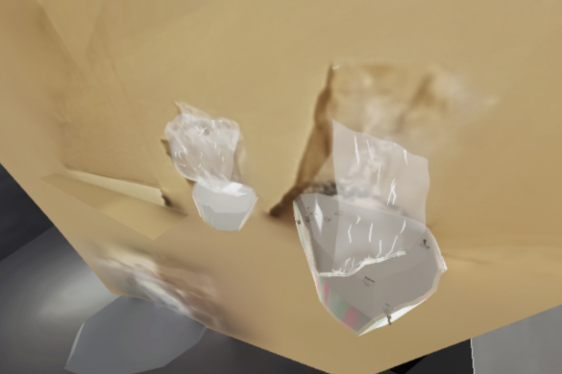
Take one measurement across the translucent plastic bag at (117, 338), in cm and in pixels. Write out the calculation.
True size ≈ 29.4 cm
Edges: (81, 326), (173, 359)
Size in pixels = √((173 - 81)² + (359 - 326)²) = 98 px
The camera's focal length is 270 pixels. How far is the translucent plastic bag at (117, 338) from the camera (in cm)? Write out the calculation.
Depth = focal length · true size / size in pixels = 270 · 29.4 / 98 = 81.0 cm
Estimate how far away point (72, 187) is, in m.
0.437
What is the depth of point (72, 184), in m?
0.444
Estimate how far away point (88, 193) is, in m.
0.428
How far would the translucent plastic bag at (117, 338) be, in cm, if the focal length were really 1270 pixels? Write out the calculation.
Depth = focal length · true size / size in pixels = 1270 · 29.4 / 98 = 381.0 cm
